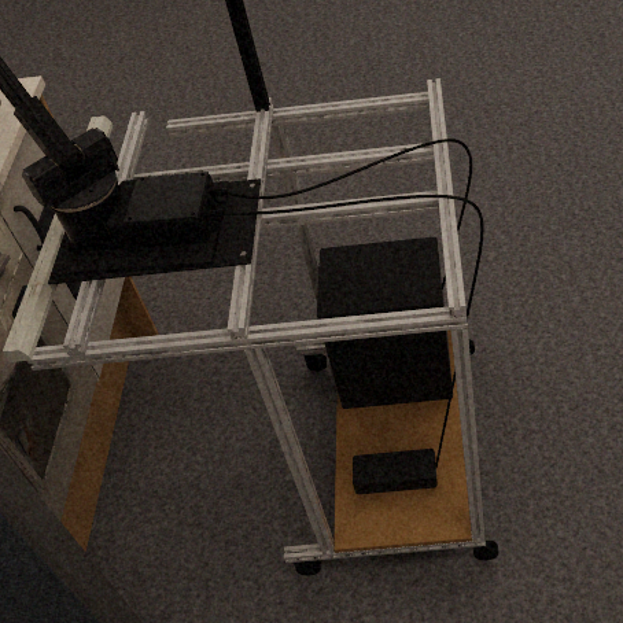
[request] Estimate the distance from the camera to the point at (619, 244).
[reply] 1.9 m
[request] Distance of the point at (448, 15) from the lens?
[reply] 2.6 m
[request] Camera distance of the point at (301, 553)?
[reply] 1.4 m
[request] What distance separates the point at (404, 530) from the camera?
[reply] 1.4 m
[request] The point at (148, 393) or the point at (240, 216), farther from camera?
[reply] the point at (148, 393)
